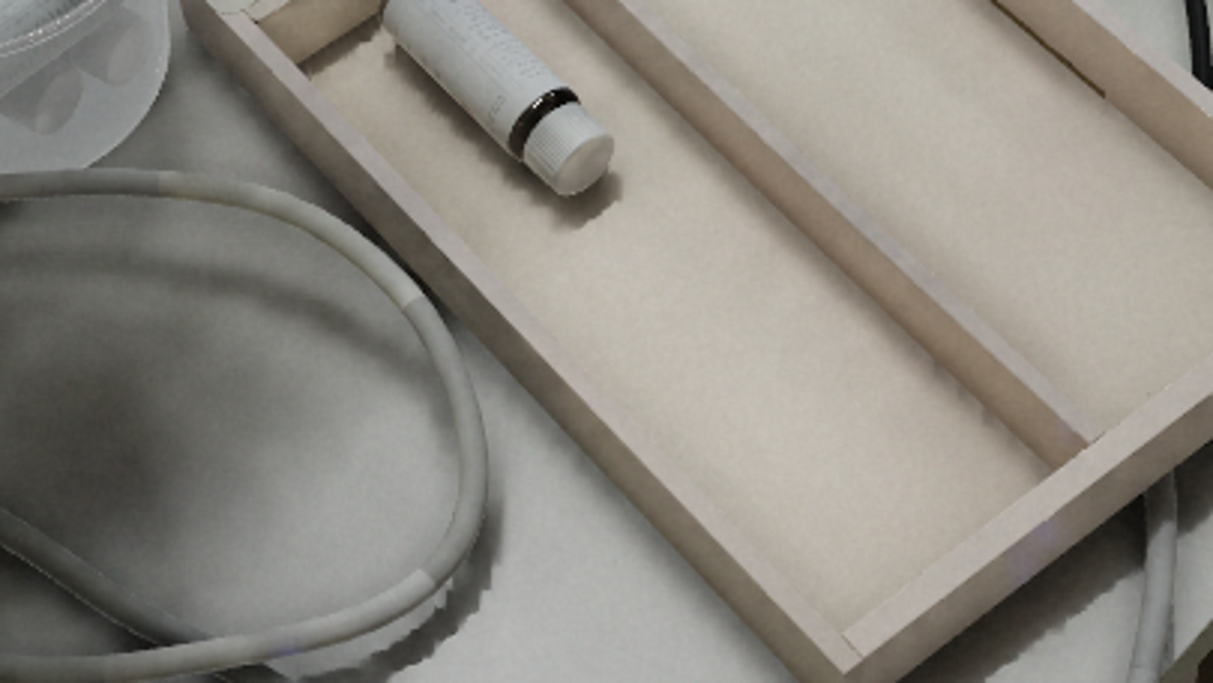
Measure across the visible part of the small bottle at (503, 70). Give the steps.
Physical span ≈ 2.4 cm
Edges: (464, 110), (526, 48)
Span in pixels = √((526 − 464)² + (110 − 48)²) = 88 px
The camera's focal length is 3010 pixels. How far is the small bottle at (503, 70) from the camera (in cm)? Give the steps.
Distance from the camera = focal length × physical span / span in pixels = 3010 × 2.4 / 88 = 82.1 cm
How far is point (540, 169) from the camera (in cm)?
79.7
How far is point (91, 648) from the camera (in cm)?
73.6
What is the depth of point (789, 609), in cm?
70.4
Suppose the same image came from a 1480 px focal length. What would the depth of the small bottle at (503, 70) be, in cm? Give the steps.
Distance from the camera = focal length × physical span / span in pixels = 1480 × 2.4 / 88 = 40.4 cm
